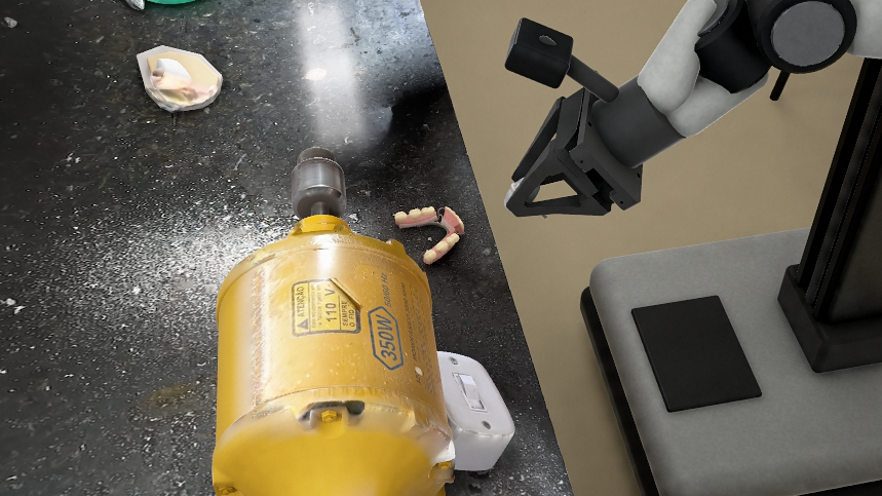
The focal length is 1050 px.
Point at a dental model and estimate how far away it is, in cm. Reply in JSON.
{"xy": [187, 81], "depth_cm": 100.1}
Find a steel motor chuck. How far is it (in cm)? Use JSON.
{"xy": [308, 188], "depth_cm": 74.8}
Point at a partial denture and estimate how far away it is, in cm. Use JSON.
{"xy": [429, 217], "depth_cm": 89.1}
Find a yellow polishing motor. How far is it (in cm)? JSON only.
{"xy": [372, 378], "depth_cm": 58.2}
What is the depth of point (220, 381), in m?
0.622
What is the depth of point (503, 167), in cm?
221.9
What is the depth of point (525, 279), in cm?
200.5
